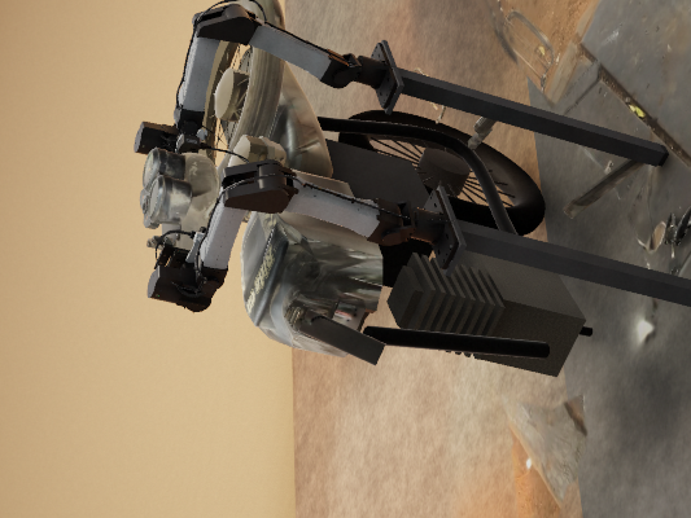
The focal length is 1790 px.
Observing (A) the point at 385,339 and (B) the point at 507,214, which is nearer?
(A) the point at 385,339

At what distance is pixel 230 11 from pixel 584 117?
49.33 inches

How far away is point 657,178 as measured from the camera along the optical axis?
4403mm

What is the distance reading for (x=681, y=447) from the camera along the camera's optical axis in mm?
4043

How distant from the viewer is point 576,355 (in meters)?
4.574

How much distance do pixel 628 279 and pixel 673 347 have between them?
0.458 metres

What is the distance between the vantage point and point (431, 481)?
518.4 centimetres

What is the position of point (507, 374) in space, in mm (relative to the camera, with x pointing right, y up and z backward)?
(444, -318, -4896)

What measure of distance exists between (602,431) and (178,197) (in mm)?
1288

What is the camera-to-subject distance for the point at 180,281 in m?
3.626

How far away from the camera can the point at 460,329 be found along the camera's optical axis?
13.280ft

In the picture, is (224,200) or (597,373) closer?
(224,200)

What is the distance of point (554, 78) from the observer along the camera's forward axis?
504.4 centimetres

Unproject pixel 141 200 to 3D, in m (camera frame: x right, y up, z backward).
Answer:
(-0.444, 0.129, -3.891)

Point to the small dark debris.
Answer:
(682,229)

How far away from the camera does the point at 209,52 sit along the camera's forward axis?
13.034 ft

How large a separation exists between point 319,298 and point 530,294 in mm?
606

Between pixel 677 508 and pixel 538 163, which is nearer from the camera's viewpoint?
pixel 677 508
